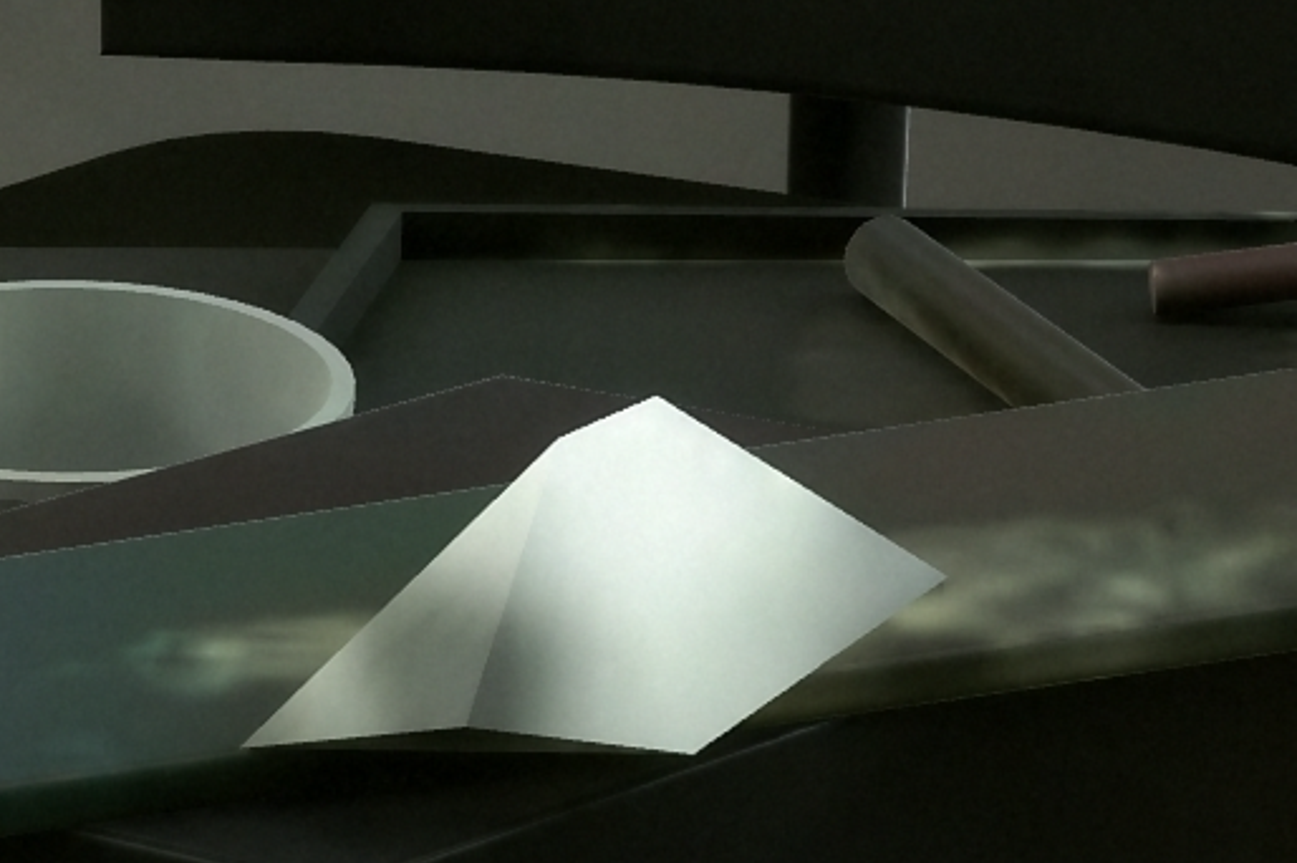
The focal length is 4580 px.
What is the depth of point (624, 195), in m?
1.434
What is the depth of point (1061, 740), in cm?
38.8
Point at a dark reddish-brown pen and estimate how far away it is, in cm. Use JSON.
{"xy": [1257, 276], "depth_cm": 64.4}
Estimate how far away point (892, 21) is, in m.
1.416
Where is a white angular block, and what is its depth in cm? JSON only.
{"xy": [574, 591], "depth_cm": 34.5}
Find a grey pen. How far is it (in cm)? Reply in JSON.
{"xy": [929, 281], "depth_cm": 63.0}
